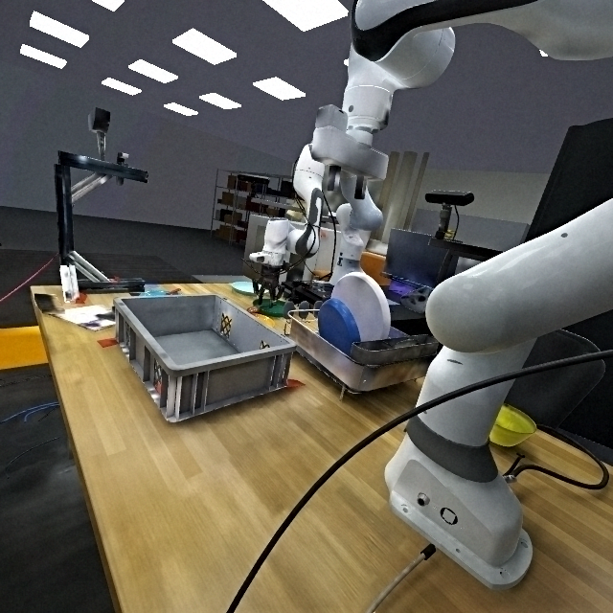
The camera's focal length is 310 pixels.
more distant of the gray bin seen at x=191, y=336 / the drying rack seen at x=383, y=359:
the gray bin
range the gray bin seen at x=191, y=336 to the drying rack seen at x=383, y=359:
22.1in
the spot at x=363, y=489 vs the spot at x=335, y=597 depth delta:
6.0in
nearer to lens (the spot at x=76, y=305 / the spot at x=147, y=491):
the spot at x=147, y=491
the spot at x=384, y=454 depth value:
23.6in
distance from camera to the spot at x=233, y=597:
13.3in
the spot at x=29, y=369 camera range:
69.0in
